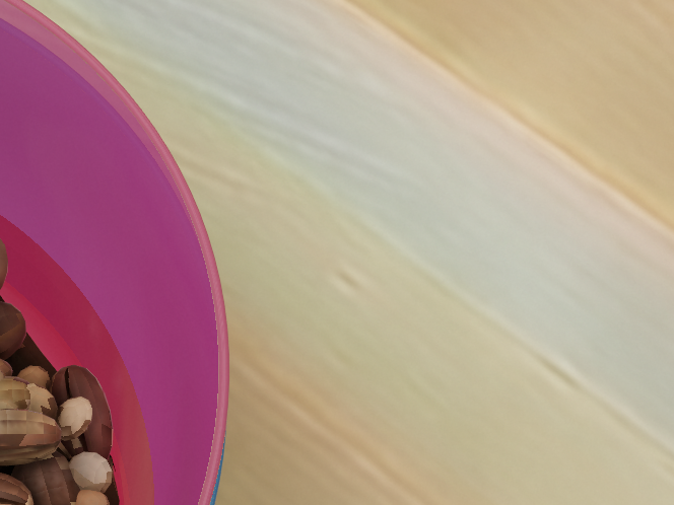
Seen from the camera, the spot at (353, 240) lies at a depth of 34 cm.
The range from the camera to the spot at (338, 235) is 34 cm.
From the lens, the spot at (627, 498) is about 33 cm away.
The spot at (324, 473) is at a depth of 33 cm.
